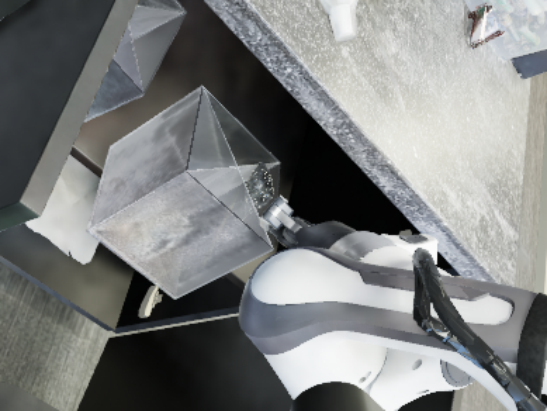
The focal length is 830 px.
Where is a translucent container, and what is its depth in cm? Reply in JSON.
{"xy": [176, 162], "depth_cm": 88.0}
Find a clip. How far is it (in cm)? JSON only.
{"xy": [477, 27], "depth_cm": 103.1}
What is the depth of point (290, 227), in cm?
86.7
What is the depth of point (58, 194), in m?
1.39
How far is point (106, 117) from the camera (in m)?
1.09
